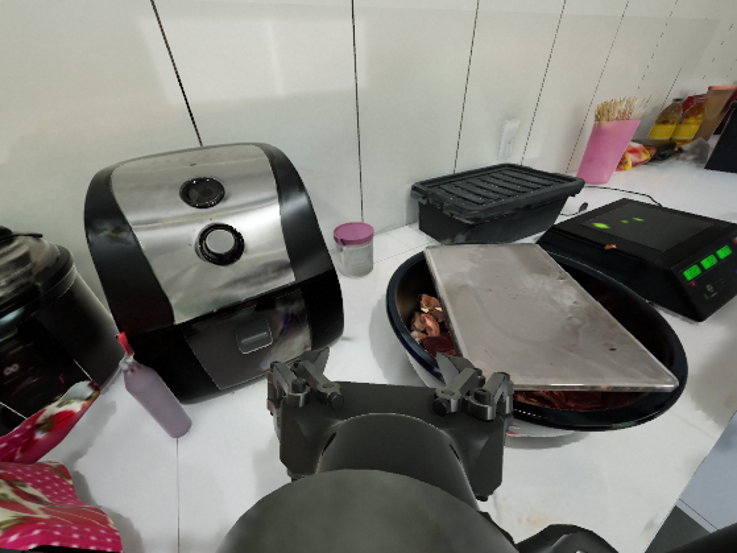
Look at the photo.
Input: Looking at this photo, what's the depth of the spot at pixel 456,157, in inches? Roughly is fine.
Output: 37 in
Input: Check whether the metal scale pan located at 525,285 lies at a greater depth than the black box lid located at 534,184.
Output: no
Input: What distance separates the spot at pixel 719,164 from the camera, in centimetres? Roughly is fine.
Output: 128 cm
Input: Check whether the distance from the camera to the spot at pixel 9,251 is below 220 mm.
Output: no
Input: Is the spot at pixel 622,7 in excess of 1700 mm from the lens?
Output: no
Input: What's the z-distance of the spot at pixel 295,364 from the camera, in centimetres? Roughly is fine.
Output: 16 cm
